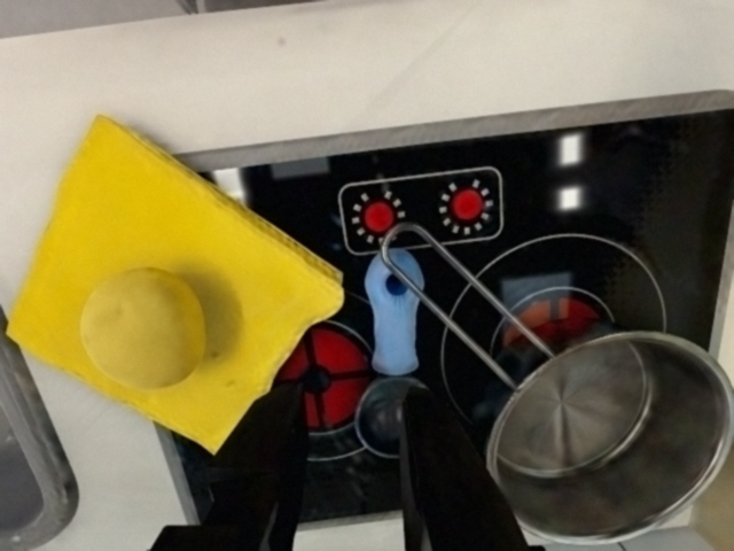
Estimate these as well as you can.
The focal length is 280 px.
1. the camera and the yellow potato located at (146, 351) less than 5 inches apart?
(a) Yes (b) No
a
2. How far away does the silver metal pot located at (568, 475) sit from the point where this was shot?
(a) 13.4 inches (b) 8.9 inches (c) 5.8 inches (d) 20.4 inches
c
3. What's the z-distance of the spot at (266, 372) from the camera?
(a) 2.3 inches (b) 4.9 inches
b
